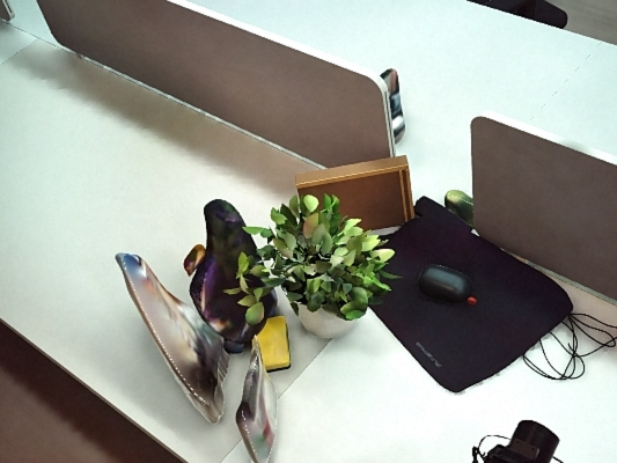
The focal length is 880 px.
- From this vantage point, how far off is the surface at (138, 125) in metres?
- Somewhere near 2.22 m.
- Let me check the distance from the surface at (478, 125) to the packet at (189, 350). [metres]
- About 0.66 m, straight-line.
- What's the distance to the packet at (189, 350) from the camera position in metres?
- Maybe 1.61 m.
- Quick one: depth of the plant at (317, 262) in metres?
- 1.48 m from the camera.
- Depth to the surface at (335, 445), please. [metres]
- About 1.53 m.
